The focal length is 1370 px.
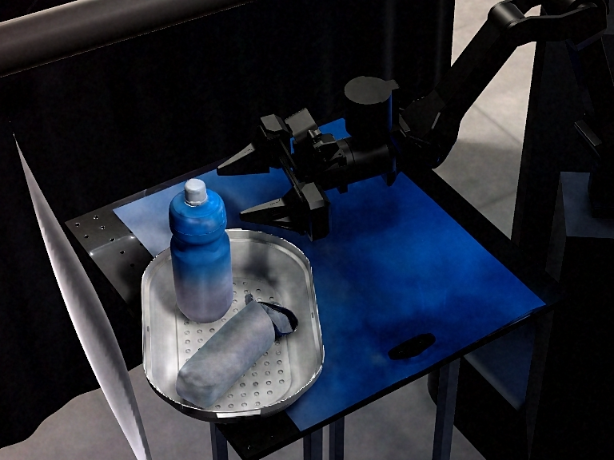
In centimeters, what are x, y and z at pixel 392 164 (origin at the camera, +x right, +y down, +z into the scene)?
(10.5, -8.1, 169.0)

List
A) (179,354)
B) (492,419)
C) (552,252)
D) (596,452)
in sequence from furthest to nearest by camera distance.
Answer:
(492,419)
(596,452)
(552,252)
(179,354)

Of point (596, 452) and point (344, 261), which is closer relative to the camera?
point (344, 261)

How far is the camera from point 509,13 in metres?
1.629

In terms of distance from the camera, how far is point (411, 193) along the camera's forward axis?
1.950 metres

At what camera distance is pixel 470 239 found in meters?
1.877

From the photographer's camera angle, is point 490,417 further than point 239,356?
Yes

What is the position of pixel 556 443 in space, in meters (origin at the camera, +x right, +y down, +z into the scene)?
(0.400, 0.342, 2.186)

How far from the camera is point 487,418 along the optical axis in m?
2.410

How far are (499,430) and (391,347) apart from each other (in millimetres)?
727

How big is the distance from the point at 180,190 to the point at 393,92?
17.42 inches

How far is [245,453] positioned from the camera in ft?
5.275

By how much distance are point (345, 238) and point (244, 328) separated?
0.261 meters

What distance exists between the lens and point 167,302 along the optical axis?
1.787 m

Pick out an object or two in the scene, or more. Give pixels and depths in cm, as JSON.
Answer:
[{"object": "blue water bottle", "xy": [197, 296], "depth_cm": 171.2}]

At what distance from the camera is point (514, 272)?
1.831 meters

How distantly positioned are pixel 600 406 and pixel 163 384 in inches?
30.52

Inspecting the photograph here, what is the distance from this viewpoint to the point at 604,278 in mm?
1935
